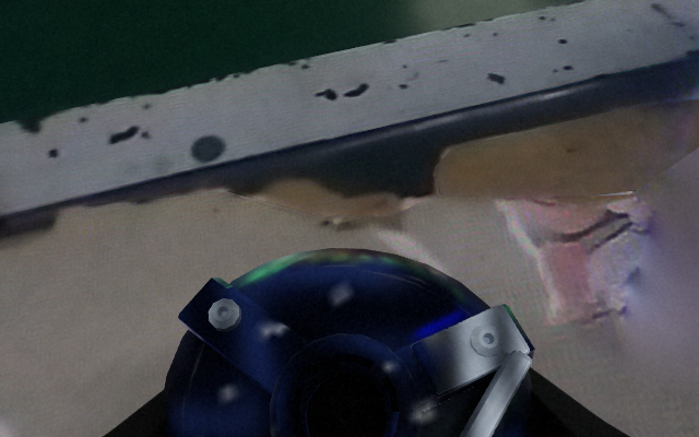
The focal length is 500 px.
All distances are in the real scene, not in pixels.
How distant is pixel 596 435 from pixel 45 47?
282 millimetres

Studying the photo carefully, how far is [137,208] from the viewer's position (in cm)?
19.9

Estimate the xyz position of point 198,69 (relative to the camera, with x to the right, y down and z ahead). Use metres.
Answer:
(-0.073, -0.072, 0.238)

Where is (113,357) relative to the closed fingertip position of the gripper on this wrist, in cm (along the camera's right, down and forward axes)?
(-8.2, 1.2, 5.9)

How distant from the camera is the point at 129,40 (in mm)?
249

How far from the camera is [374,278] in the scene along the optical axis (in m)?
0.09

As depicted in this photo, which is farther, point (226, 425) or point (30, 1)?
point (30, 1)

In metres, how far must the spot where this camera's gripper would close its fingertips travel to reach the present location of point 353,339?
0.04

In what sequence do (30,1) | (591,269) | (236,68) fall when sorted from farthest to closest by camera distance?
(30,1) → (236,68) → (591,269)

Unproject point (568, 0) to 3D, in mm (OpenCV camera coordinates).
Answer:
(113, -112, 256)

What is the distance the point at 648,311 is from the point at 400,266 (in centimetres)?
12.8

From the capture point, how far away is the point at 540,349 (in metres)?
0.17

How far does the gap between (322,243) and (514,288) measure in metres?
0.07

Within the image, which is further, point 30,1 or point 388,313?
point 30,1

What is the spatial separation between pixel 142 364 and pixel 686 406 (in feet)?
0.59

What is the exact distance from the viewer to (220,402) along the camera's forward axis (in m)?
0.08

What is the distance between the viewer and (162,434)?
8.1 cm

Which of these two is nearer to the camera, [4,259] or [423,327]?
[423,327]

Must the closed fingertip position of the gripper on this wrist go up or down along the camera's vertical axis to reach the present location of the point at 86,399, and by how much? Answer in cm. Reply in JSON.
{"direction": "down", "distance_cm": 2.4}

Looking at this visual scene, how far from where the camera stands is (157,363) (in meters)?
0.17

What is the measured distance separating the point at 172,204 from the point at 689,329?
19.6cm

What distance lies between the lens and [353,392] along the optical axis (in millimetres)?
85

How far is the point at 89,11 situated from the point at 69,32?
17 millimetres

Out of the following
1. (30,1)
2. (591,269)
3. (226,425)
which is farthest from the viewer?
(30,1)

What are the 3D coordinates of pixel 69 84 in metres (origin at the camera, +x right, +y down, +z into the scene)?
(-0.133, -0.063, 0.235)

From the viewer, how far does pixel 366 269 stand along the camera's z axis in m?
0.09

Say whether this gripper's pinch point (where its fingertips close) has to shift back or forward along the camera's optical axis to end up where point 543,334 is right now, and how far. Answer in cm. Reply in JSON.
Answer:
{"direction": "forward", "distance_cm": 6.0}
